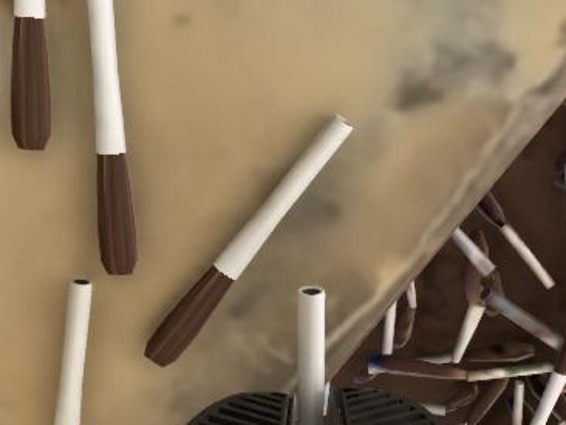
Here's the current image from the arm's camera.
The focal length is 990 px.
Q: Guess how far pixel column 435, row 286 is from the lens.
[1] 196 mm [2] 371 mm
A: [2] 371 mm
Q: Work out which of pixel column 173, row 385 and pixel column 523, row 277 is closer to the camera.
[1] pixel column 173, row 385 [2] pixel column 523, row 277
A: [1] pixel column 173, row 385
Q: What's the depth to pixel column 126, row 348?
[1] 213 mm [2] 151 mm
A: [1] 213 mm
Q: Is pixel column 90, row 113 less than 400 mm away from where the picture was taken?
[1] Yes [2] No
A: [1] Yes
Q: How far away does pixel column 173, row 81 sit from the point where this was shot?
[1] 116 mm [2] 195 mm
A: [2] 195 mm
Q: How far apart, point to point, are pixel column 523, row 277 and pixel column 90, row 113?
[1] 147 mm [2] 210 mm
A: [2] 210 mm
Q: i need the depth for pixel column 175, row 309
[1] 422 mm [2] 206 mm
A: [2] 206 mm
